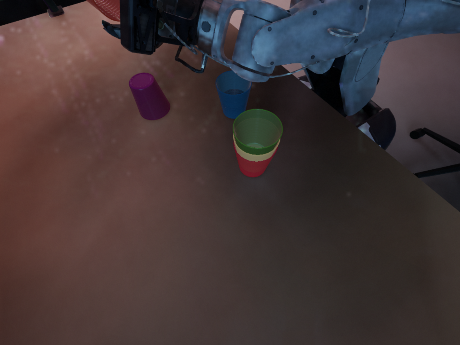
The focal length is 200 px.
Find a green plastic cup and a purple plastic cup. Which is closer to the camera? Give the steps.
Green plastic cup: at (256, 133), depth ≈ 36.8 cm
Purple plastic cup: at (144, 84), depth ≈ 42.2 cm
Compare the depths: 36.8 < 42.2
Answer: green plastic cup
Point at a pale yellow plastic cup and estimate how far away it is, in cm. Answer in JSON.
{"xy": [254, 159], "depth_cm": 32.2}
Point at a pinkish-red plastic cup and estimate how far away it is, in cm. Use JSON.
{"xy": [249, 170], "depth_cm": 36.7}
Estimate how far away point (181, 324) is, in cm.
29.7
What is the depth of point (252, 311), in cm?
30.1
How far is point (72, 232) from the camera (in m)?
0.36
